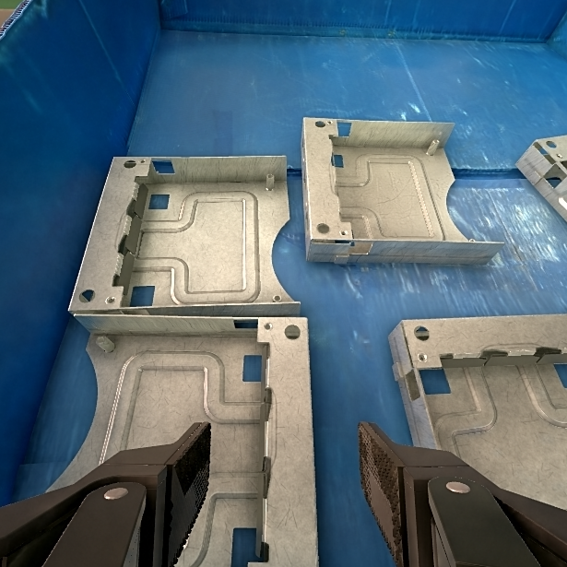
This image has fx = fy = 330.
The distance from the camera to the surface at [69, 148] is 19.4 cm.
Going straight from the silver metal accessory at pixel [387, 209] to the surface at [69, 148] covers 20.5 cm.
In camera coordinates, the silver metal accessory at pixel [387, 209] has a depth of 23.1 cm.
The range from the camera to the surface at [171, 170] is 25.1 cm.
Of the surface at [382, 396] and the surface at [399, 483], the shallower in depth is the surface at [399, 483].
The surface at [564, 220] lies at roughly 23.7 cm from the camera.
